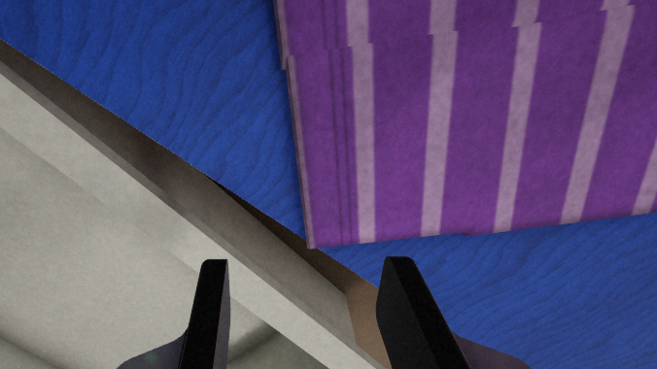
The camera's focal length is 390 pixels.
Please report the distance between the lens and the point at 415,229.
17.2 cm

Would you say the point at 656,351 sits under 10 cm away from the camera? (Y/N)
N

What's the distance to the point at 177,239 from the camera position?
19.2 cm

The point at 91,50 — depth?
12.2 cm

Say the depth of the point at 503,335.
21.8 cm

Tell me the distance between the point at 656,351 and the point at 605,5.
19.3 cm

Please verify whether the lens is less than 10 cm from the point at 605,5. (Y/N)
N

